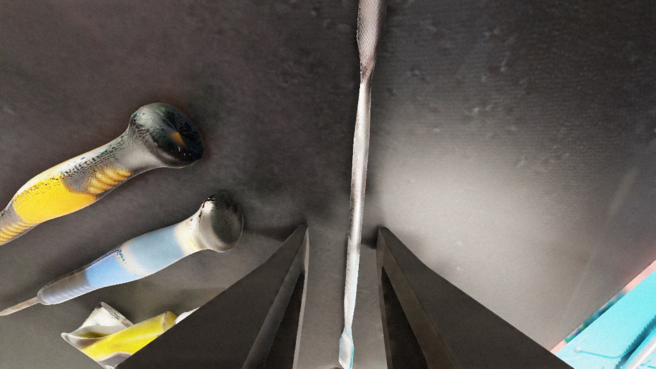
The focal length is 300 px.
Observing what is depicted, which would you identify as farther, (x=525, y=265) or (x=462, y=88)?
(x=525, y=265)

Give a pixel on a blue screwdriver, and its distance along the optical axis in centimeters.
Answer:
(127,266), 10.9 centimeters

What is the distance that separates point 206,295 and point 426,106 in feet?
0.406

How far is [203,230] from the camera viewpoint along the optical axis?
96 millimetres

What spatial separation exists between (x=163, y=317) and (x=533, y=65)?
0.538ft

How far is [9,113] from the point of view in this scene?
98 mm

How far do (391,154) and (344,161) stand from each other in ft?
0.050

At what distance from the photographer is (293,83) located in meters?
0.090

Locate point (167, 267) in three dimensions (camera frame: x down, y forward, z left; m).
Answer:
(0.036, 0.132, 0.070)

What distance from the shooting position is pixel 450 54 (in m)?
0.084

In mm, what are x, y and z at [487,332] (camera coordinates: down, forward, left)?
(26, 54, -28)

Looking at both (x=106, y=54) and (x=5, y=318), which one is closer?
(x=106, y=54)

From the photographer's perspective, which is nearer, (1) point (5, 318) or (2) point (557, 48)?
(2) point (557, 48)

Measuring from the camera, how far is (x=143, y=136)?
3.16 inches

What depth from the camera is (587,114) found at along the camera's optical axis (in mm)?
91

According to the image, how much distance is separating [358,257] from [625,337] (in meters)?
0.133

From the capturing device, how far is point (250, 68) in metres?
0.088

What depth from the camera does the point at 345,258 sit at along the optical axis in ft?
0.409
